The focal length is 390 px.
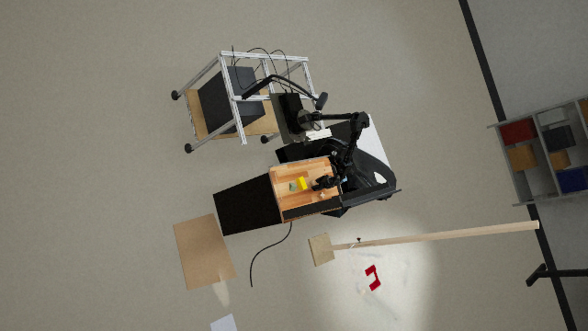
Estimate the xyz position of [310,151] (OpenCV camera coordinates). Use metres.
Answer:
(0.095, -0.084, 2.270)

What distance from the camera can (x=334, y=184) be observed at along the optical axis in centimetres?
174.2

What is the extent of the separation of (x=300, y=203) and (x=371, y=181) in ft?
1.823

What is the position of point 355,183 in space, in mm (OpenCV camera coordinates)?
(324, 95, 2042)

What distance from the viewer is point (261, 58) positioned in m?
1.863

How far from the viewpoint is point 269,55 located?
6.176 feet

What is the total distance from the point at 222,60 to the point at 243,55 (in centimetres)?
10.3

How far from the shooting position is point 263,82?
1590mm

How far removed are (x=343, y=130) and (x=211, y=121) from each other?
2.434 feet

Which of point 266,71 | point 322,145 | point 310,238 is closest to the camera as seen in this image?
point 266,71

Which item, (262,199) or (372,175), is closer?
(262,199)

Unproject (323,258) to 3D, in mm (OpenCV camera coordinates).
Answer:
(193, 604, 2496)

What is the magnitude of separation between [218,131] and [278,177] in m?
0.363

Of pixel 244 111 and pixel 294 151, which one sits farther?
pixel 294 151

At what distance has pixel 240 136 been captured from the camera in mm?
1690

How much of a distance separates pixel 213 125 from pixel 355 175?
78.1cm

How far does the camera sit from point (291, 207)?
1748 millimetres

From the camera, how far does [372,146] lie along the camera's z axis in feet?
7.664

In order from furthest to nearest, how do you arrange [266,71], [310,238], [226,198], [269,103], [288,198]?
[310,238] > [269,103] > [226,198] > [266,71] > [288,198]

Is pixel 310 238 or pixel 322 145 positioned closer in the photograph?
pixel 322 145

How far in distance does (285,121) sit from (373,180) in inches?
26.69

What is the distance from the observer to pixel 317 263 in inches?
96.51

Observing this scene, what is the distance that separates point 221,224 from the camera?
2.087 m
